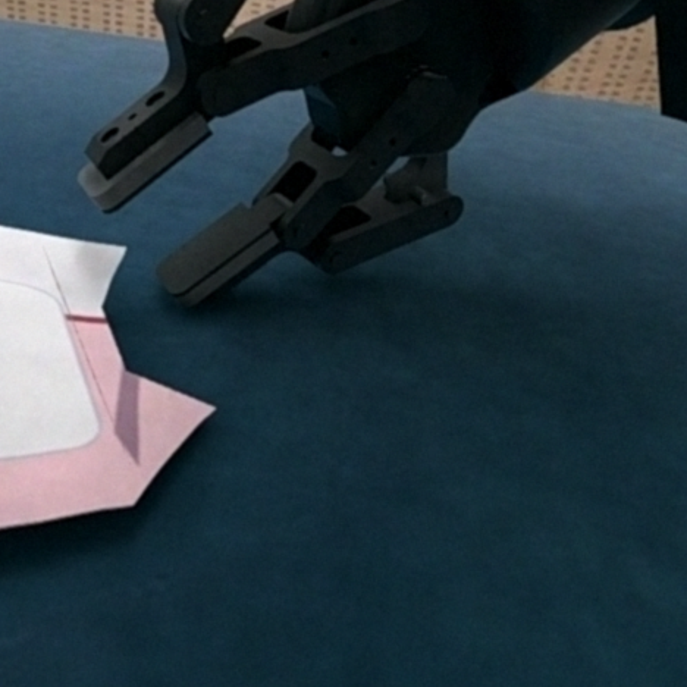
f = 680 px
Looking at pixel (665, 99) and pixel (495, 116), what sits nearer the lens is pixel (665, 99).
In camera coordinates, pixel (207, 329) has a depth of 20.5 centimetres.
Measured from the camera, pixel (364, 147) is 20.7 centimetres away.
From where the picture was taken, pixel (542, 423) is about 19.4 centimetres away.
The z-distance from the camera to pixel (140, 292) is 21.7 centimetres.
